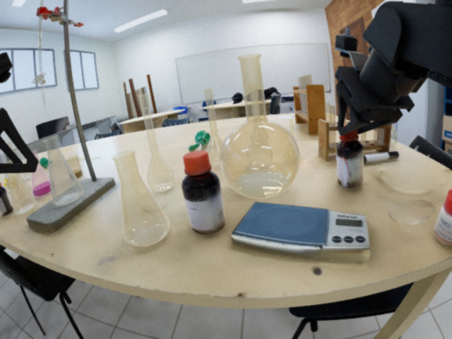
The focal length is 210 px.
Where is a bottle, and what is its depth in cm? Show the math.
Location: (208, 206)
Edges: (186, 206), (223, 200)
Apparent size = sqrt((223 - 186)^2 + (206 - 200)^2) = 37 px
Physical size ≈ 4.4 cm
Depth = focal length * physical size / apparent size = 210 * 4.4 / 37 = 25.0 cm
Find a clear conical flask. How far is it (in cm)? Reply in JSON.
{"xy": [70, 191], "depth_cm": 33.8}
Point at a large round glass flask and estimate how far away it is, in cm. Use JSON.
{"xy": [244, 162], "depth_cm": 28.2}
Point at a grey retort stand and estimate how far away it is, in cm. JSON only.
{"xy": [45, 215], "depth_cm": 29.7}
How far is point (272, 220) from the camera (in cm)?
23.8
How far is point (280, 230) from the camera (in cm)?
21.9
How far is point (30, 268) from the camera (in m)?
0.566
